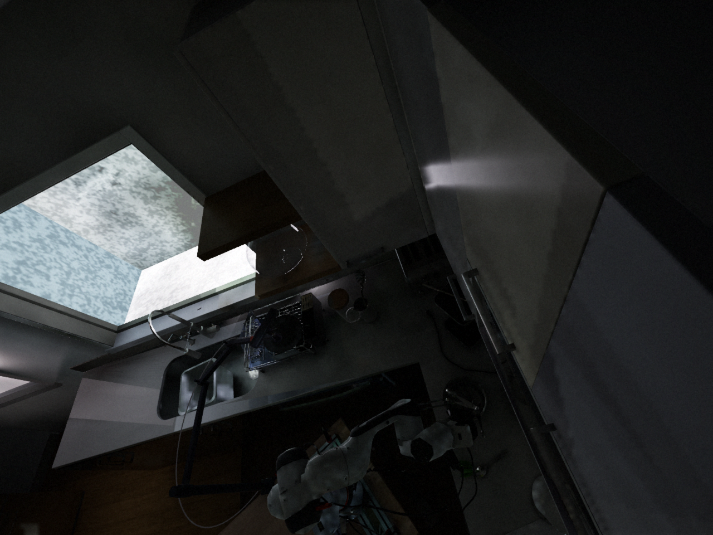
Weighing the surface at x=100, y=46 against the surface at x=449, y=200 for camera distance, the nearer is the surface at x=449, y=200.
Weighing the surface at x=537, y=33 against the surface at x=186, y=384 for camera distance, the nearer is the surface at x=537, y=33.
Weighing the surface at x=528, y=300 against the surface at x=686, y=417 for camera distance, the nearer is the surface at x=686, y=417.
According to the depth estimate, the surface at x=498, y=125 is 26.0cm from the camera.
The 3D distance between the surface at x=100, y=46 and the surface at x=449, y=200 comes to 106.9cm.
